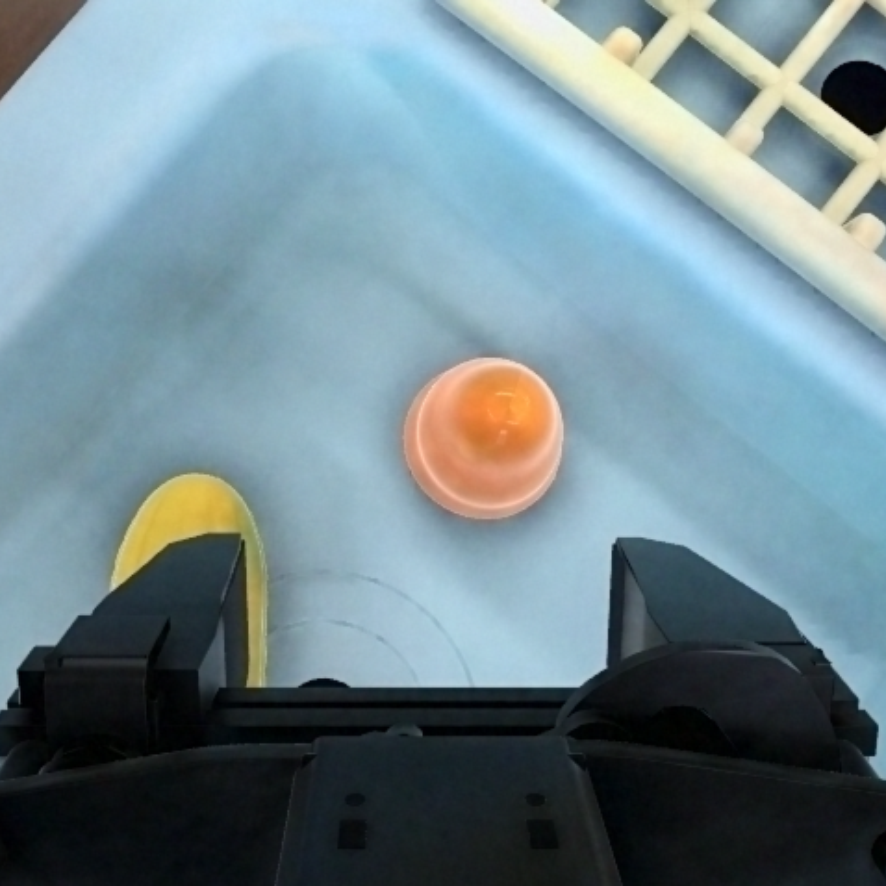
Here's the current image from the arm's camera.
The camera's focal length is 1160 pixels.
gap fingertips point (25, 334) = 3.1 inches
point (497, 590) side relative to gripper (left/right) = right
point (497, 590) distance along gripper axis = 2.4 inches
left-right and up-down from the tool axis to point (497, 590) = right 0.6 inches / down 0.9 inches
